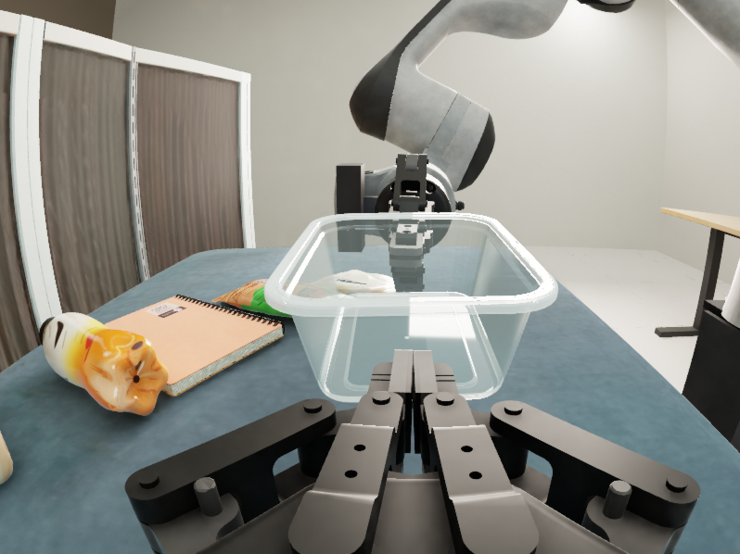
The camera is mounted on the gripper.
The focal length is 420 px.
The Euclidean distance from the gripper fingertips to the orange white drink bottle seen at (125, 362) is 23.3 centimetres.
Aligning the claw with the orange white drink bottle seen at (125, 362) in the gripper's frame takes 20.9 centimetres to the left and 4.0 centimetres down.
